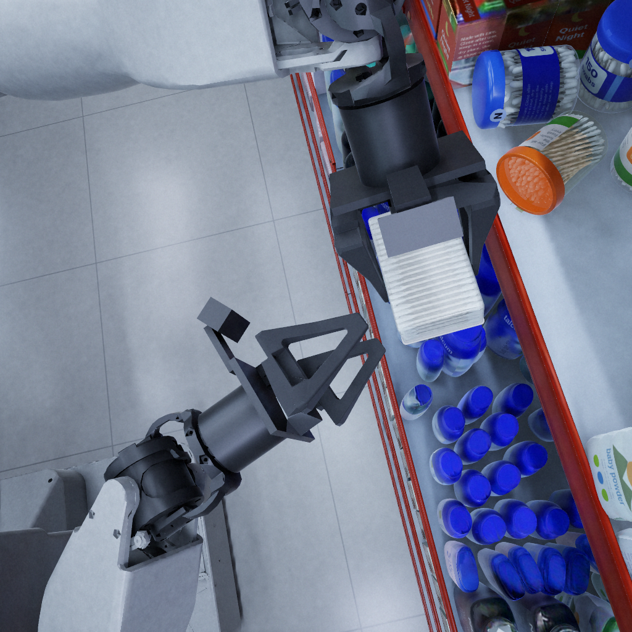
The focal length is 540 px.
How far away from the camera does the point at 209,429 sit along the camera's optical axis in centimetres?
42.0

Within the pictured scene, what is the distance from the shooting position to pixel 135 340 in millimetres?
1675

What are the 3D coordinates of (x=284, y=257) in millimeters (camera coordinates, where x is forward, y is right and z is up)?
(1717, -99, 185)

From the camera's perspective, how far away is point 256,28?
0.317m

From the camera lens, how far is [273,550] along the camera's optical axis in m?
1.451

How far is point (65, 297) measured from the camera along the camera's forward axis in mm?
1745

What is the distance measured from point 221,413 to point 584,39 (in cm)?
50.8

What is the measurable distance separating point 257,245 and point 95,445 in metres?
0.773

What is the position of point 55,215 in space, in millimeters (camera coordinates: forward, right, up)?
(1846, -889, 345)

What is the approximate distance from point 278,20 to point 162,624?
18.50 inches

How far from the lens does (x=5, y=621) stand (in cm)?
70.0

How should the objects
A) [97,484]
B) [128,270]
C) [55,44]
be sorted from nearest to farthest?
[55,44]
[97,484]
[128,270]

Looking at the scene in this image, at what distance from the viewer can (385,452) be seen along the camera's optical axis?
1.405 m

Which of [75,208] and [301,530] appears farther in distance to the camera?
[75,208]

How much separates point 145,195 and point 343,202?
162.8cm

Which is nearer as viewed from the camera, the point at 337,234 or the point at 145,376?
the point at 337,234

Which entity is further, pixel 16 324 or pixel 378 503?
pixel 16 324

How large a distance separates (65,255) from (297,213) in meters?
0.782

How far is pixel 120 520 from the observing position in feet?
1.317

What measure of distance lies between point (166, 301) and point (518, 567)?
133.6cm

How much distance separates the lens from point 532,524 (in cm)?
63.0

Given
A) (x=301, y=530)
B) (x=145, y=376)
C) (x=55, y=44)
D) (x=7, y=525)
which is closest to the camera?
(x=55, y=44)

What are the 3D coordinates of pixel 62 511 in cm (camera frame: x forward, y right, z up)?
(119.3, -56.0, -43.3)
